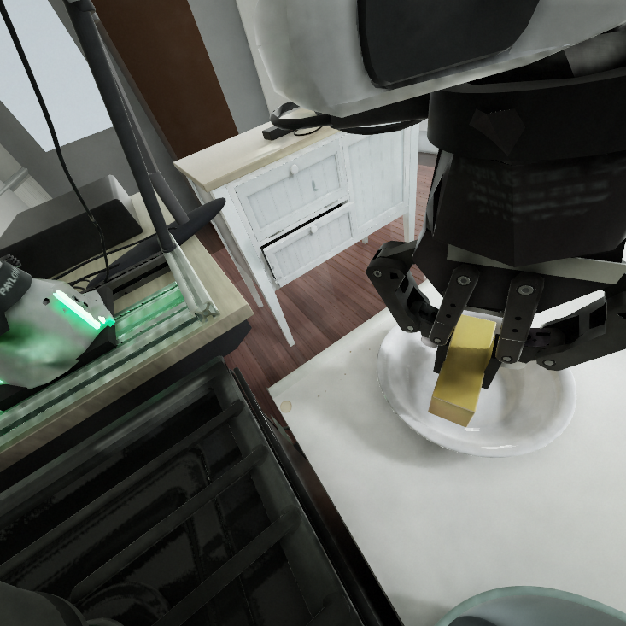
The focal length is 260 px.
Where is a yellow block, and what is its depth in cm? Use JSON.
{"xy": [459, 396], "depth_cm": 17.5}
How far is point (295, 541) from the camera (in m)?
0.167
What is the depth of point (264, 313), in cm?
177.0
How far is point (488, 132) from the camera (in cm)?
7.2
